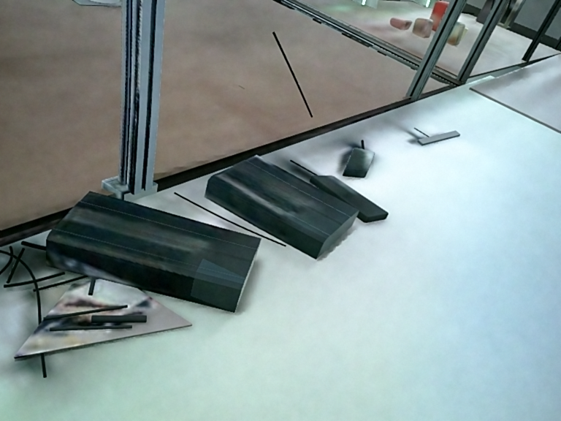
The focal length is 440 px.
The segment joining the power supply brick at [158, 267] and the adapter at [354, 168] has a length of 0.57 metres.
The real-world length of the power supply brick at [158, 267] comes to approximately 0.26 metres.
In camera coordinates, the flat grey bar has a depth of 1.33 metres.
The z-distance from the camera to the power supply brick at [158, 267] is 0.57 metres.
